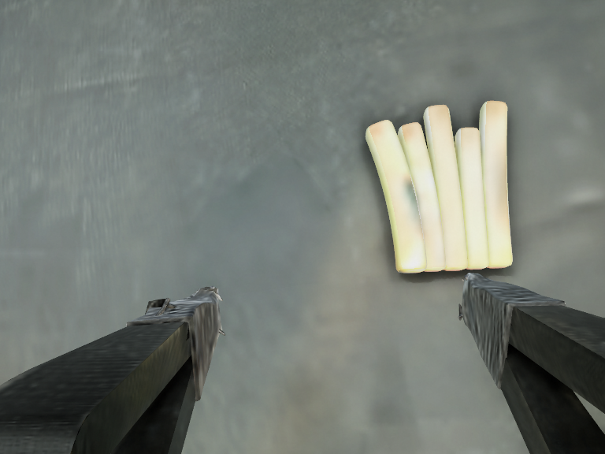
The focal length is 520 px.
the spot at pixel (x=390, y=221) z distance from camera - 20.4cm
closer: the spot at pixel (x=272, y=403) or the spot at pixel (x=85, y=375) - the spot at pixel (x=85, y=375)
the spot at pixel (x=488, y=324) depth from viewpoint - 13.1cm
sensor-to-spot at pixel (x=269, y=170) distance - 21.6cm
